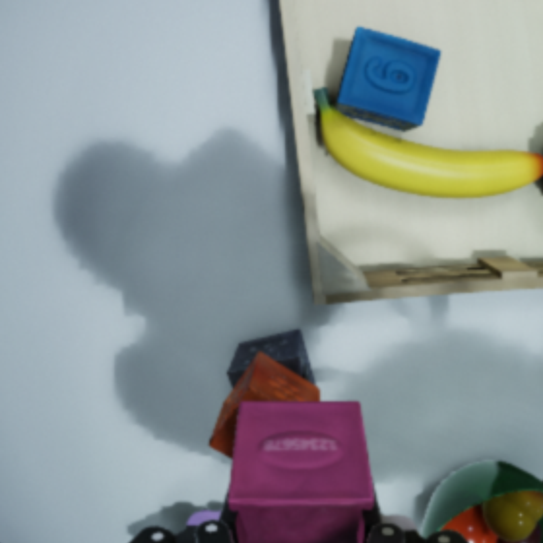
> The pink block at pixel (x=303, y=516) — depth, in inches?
Close to 5.4 inches.
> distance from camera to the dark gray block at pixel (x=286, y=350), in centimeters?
31.1 centimeters or so.
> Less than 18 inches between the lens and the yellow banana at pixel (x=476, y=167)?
Yes.
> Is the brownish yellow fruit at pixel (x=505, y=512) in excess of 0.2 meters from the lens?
Yes.
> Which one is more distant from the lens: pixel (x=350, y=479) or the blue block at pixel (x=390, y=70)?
The blue block at pixel (x=390, y=70) is the farther one.
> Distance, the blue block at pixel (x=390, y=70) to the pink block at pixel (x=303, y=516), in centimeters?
Best guess: 24.7 centimeters.
